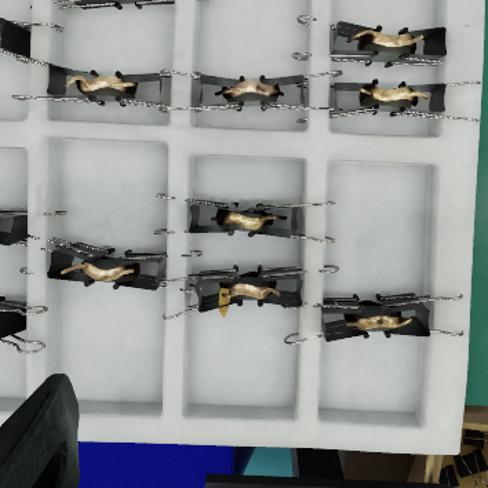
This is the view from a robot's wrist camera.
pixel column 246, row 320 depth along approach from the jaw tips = 215 mm
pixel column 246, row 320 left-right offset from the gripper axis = left 25 mm
